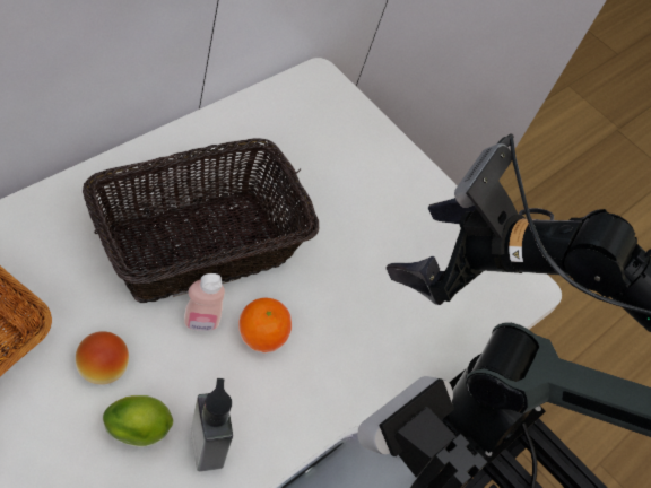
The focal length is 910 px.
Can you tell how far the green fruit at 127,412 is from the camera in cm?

110 cm

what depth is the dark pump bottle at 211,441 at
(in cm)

106 cm

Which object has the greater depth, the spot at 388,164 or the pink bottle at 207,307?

the spot at 388,164

